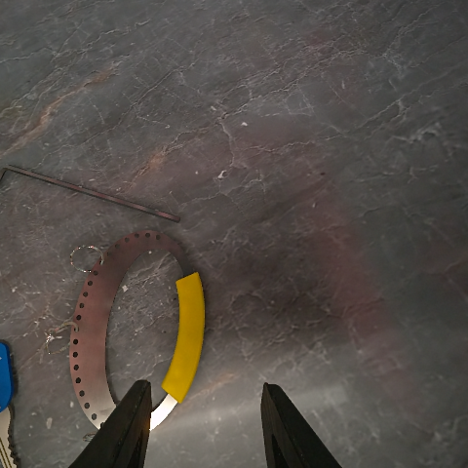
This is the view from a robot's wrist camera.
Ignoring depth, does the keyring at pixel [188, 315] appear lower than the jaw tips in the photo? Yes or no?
no
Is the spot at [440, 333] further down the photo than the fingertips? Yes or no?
no
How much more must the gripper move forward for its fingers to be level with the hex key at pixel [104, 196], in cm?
about 12.5 centimetres
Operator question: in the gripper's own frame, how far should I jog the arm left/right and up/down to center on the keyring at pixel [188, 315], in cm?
left by 1.1 centimetres, down by 2.0 centimetres
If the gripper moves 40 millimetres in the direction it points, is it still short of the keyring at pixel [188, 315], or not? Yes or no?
yes
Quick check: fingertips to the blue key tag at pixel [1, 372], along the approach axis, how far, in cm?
about 6.5 centimetres
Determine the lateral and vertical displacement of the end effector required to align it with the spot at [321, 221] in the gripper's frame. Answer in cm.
right by 8.4 centimetres, up by 3.7 centimetres
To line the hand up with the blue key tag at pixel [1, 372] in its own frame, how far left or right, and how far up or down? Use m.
left by 0.143 metres, down by 0.062 metres
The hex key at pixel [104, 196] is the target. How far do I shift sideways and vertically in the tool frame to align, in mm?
left by 79 millimetres, up by 52 millimetres
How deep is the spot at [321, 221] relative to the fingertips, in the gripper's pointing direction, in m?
about 0.107 metres
